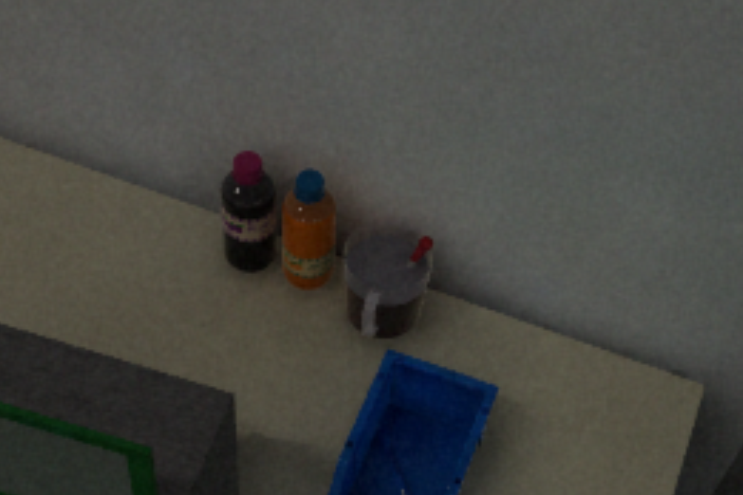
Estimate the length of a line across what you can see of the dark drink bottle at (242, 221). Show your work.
Real span ≈ 5.6 cm
Opposite edges: (222, 221), (276, 221)
Span in the image = 276 − 222 = 54 px
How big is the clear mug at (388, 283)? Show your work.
Real span ≈ 12.8 cm
Opposite edges: (388, 219), (388, 337)
Span in the image = 337 − 219 = 118 px
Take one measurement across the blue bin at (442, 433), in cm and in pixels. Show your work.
Real span ≈ 12.1 cm
Opposite edges: (350, 431), (466, 470)
Span in the image = √((466 − 350)² + (470 − 431)²) = 122 px
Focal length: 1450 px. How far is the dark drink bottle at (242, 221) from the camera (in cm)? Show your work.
Distance from the camera = focal length × real span ÷ span in the image = 1450 × 5.6 ÷ 54 = 150.4 cm
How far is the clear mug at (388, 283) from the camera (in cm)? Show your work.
Distance from the camera = focal length × real span ÷ span in the image = 1450 × 12.8 ÷ 118 = 157.3 cm
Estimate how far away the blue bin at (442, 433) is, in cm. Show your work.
Distance from the camera = focal length × real span ÷ span in the image = 1450 × 12.1 ÷ 122 = 143.8 cm
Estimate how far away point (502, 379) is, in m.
1.579
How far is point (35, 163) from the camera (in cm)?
163.0
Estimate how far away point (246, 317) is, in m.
1.569
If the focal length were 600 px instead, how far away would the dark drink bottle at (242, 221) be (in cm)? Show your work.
Distance from the camera = focal length × real span ÷ span in the image = 600 × 5.6 ÷ 54 = 62.2 cm
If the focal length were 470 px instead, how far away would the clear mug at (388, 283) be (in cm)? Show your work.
Distance from the camera = focal length × real span ÷ span in the image = 470 × 12.8 ÷ 118 = 51.0 cm
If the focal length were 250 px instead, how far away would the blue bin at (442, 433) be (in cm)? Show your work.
Distance from the camera = focal length × real span ÷ span in the image = 250 × 12.1 ÷ 122 = 24.8 cm
